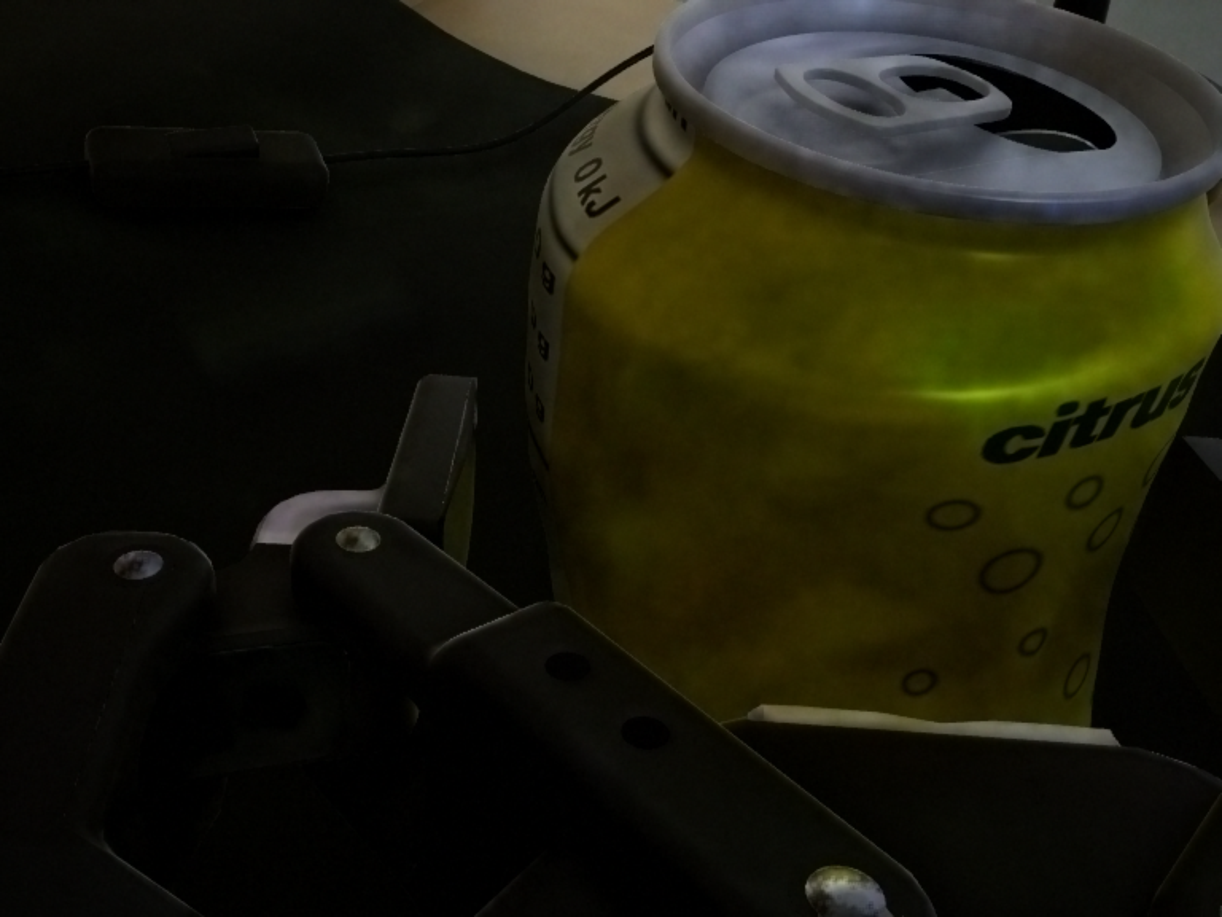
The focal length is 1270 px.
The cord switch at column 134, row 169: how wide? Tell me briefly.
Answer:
Approximately 20 millimetres.
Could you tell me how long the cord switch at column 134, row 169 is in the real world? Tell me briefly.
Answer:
It's about 57 millimetres long.
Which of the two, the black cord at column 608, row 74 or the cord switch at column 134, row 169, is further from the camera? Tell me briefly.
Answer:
Probably the black cord.
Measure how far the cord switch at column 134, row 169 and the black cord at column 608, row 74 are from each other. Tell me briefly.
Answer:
Somewhere around 147 millimetres.
